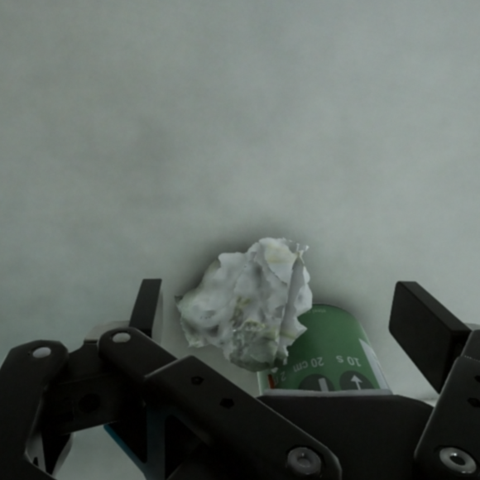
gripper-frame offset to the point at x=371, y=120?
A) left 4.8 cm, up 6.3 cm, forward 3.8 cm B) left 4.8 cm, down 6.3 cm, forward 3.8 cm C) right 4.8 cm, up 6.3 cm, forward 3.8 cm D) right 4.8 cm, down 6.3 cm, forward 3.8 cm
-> C)
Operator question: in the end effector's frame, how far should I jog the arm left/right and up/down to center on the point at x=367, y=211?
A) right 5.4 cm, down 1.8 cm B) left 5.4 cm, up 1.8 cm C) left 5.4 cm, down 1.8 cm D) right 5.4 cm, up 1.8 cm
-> D)
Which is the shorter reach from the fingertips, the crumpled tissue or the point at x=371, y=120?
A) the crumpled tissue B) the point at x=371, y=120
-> A)
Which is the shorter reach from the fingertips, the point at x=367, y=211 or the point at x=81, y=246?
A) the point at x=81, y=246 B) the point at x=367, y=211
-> B)
